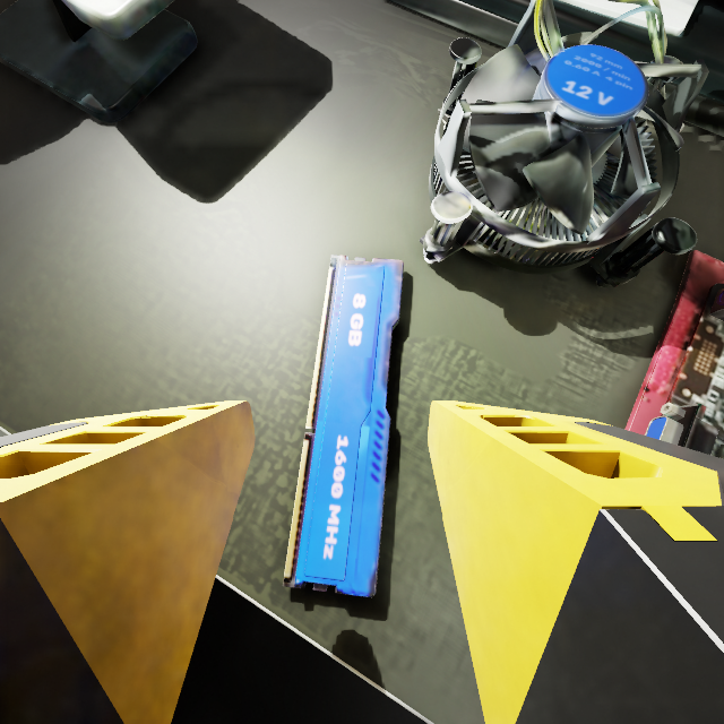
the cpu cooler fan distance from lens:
5 inches
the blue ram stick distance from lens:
5 inches
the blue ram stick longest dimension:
5 inches
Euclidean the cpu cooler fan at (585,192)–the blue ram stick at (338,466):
5 inches
